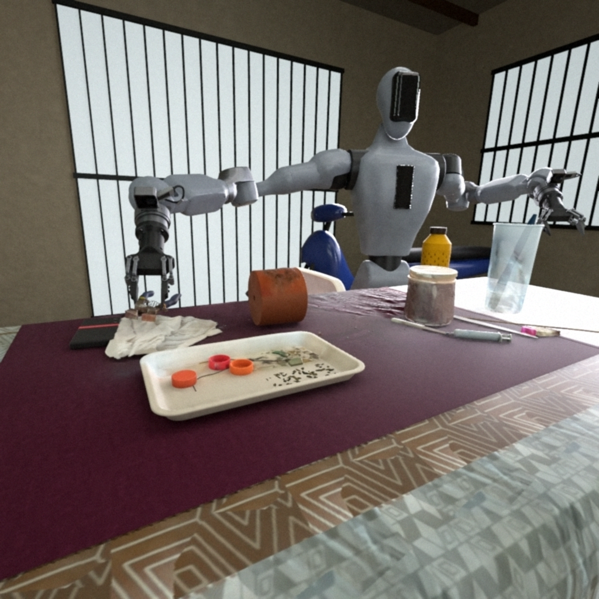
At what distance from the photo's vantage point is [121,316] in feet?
2.58

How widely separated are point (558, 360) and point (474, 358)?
144mm

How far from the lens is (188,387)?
47.5 cm

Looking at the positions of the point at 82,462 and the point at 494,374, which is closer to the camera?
the point at 82,462

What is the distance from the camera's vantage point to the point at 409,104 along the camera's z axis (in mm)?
1158

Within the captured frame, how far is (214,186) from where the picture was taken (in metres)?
0.96

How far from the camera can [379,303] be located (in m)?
0.96

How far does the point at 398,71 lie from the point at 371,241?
21.41 inches

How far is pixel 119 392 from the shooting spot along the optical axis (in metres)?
0.47

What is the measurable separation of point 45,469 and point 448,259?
85.1cm

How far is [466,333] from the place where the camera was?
0.69 metres

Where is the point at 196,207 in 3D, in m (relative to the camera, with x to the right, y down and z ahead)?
(-0.262, -0.235, 0.911)

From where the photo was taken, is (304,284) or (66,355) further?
(304,284)

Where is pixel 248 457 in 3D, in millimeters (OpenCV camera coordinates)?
(-50, 155, 351)

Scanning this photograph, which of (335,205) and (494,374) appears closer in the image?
(494,374)

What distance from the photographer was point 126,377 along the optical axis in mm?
510

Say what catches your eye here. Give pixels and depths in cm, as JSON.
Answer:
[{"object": "plastic syringe", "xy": [484, 335], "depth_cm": 68.4}, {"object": "white tray", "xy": [212, 398], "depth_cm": 44.9}, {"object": "orange clay pot", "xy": [280, 301], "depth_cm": 70.0}, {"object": "translucent plastic container", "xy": [510, 240], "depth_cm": 84.7}]

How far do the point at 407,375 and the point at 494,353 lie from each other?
0.675ft
